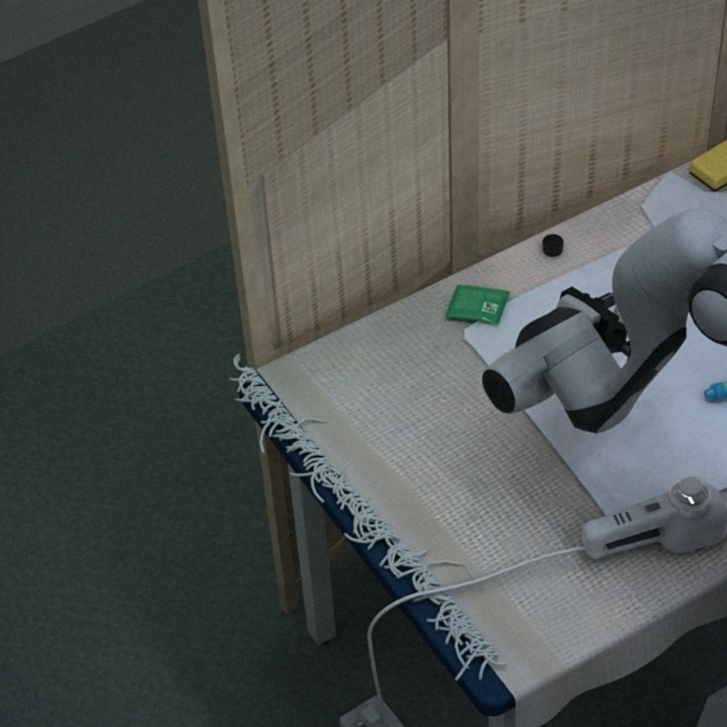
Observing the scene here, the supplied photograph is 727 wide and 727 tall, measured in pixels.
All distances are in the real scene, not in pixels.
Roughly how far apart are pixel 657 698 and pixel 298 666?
0.659m

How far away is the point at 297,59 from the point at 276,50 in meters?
0.055

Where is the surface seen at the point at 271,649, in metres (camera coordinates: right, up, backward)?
(-0.172, -0.535, -3.458)

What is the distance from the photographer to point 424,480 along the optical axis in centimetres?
279.6

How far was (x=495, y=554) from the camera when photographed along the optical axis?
8.857 feet

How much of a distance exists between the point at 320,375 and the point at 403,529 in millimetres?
335

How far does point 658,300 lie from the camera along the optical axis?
2350mm

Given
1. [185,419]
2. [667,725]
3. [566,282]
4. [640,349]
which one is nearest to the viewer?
[640,349]

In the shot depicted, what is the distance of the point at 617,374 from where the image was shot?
2.500 meters

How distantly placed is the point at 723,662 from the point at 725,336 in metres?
1.337

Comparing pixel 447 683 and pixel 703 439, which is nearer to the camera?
pixel 703 439

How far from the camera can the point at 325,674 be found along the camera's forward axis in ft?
11.212

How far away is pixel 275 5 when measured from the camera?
2571 mm

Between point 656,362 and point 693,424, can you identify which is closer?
point 656,362

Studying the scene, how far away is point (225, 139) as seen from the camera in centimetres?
262.5

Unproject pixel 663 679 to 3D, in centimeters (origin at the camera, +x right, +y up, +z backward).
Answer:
(54.8, -57.7, -337.8)

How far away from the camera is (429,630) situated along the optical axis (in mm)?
2620
